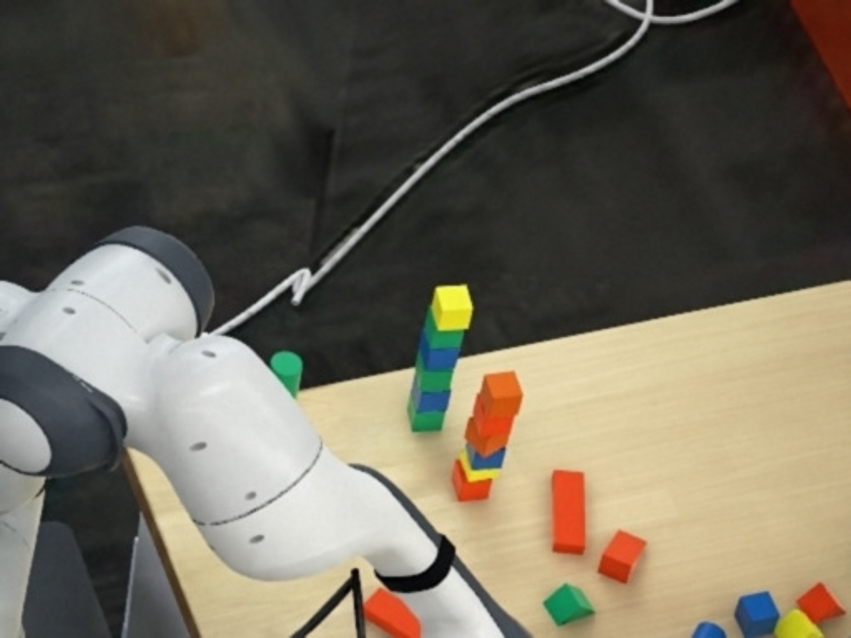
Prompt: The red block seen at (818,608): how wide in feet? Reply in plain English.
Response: The width across the red block seen at (818,608) works out to 0.1 feet.

